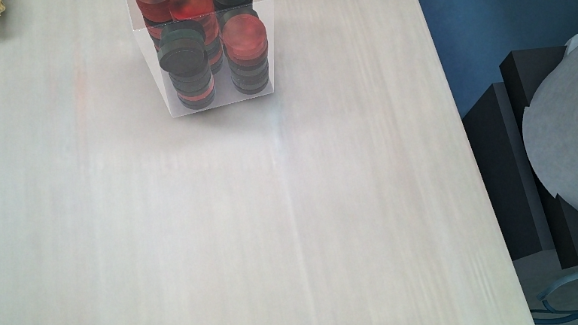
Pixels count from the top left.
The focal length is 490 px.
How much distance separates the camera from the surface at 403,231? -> approximately 36.2 centimeters
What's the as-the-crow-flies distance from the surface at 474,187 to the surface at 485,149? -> approximately 7.3 centimeters
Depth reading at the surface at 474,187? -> approximately 37.5 centimeters
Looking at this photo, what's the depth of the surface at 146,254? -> approximately 35.1 centimeters
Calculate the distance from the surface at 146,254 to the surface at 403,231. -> approximately 18.6 centimeters
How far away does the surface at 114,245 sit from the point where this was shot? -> approximately 35.2 centimeters
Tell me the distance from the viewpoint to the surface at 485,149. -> approximately 43.4 centimeters
